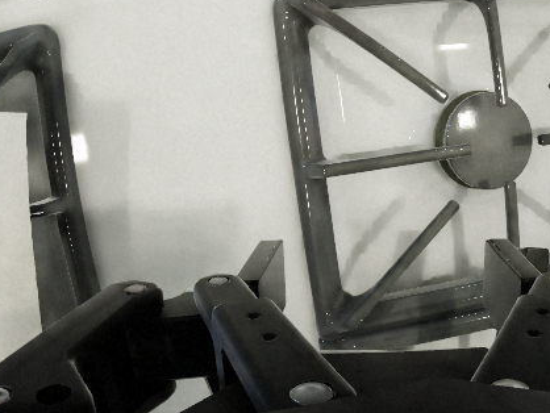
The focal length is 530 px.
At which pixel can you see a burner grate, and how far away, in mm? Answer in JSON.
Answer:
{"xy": [292, 5], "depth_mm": 301}

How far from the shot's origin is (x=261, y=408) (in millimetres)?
68

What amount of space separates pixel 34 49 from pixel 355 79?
0.705 feet

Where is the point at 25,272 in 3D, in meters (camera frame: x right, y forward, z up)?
(-0.134, 0.261, -0.035)

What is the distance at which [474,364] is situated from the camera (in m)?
0.08

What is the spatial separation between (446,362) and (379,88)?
0.968 feet

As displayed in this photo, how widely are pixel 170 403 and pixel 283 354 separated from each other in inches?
12.55

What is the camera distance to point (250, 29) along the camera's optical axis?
12.53 inches

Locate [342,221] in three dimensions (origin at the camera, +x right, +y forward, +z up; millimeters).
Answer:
(47, 363, -10)

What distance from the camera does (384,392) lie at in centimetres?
3.4

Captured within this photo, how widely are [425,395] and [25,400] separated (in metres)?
0.06

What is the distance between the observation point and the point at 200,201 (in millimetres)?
337

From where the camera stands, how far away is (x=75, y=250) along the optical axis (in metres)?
0.33

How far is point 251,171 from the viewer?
334 mm

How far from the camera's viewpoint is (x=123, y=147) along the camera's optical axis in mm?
330
